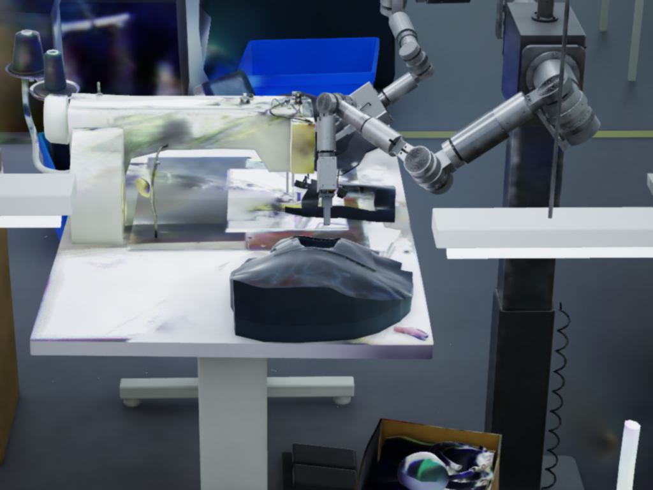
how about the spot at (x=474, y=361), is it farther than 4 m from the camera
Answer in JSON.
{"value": true}

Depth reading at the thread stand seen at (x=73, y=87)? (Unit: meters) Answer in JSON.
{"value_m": 5.0}

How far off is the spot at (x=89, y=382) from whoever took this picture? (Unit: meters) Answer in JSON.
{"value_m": 5.7}

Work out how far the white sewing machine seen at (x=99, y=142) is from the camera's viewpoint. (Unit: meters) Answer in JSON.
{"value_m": 4.5}

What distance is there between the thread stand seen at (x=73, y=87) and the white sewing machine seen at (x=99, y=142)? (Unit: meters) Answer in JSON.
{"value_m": 0.5}

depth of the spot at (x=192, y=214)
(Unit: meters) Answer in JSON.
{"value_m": 4.7}

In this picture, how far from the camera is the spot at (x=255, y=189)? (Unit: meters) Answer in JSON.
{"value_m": 4.8}

